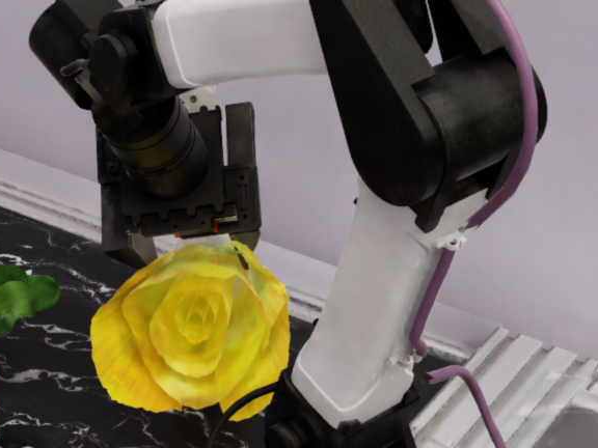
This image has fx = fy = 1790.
Could you figure out which of the yellow vegetable at (222, 345) and pixel (44, 121) is farther away? -> Pixel (44, 121) is the more distant one.
Based on this photo, what's the distance between the yellow vegetable at (222, 345) and pixel (499, 93)? A rough figure will do. -> Close to 0.4 m.
how far between pixel (44, 121) and pixel (471, 315)
A rough figure will do. -> Approximately 0.4 m.
distance camera pixel (499, 93)
A rough figure will do. -> 0.9 m.
What's the length of the vector from pixel (481, 364) to pixel (430, 428)? A rough figure will do. -> Looks like 0.1 m.
Report the depth value at pixel (260, 114). A rough figure will do. -> Maybe 1.5 m.
